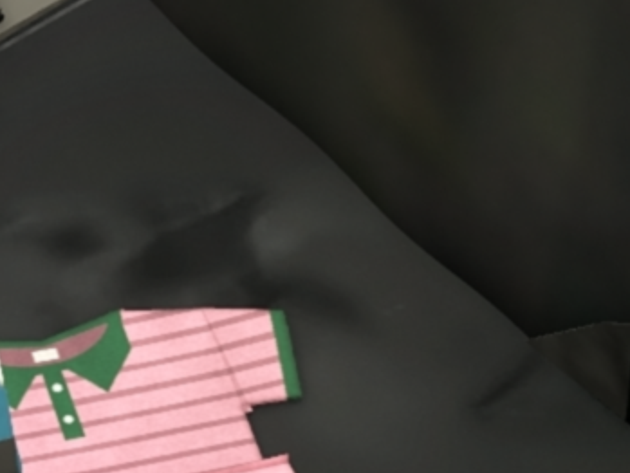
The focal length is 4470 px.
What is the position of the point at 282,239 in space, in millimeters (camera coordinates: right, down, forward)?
(-30, 2, 4120)

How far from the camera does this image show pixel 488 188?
4006mm

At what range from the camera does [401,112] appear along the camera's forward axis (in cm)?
404.1

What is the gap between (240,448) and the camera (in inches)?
155.74

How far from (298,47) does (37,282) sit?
0.331 metres

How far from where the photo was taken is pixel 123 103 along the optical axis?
165.52 inches

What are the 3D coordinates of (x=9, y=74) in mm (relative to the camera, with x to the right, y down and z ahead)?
(-288, -152, 4212)

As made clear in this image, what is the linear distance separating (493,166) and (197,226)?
305 mm

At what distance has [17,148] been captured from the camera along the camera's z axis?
4.155 meters

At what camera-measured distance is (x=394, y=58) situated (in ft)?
13.142

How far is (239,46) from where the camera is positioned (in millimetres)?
4202

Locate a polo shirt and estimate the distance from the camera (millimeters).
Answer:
(143, 445), 3947 millimeters

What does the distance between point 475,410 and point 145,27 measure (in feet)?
1.747

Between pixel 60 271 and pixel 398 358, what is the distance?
0.318 metres

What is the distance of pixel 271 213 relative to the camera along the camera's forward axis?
4138 millimetres
